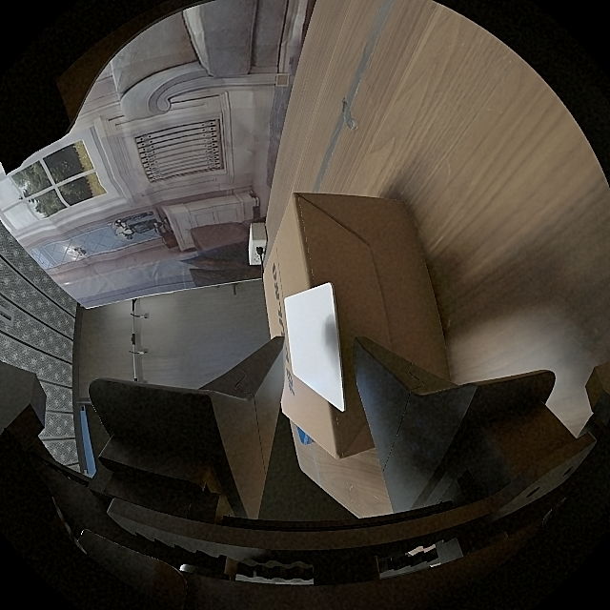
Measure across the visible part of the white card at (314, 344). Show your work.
True span ≈ 5.4 cm
Endpoints: (308, 289), (320, 395)
Span in the image = sqrt((320 - 308)^2 + (395 - 289)^2) = 107 px
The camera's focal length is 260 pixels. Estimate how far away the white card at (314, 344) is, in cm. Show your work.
Distance from the camera = focal length * true span / span in the image = 260 * 5.4 / 107 = 13.1 cm
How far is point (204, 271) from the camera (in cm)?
93.8
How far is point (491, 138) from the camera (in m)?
0.093
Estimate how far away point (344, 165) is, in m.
0.255
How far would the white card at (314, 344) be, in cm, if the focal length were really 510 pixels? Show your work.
Distance from the camera = focal length * true span / span in the image = 510 * 5.4 / 107 = 25.7 cm
